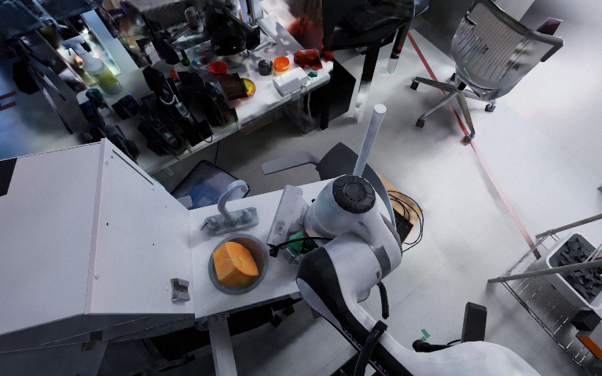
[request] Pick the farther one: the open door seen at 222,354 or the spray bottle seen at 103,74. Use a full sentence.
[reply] Checking the open door seen at 222,354 against the spray bottle seen at 103,74, the farther from the camera turns out to be the spray bottle.
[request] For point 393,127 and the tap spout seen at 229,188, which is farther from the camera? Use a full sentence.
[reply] Given point 393,127 and the tap spout seen at 229,188, the farther one from the lens is point 393,127.
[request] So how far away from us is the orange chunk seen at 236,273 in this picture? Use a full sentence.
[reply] The distance between the camera and the orange chunk seen at 236,273 comes out to 29 inches.
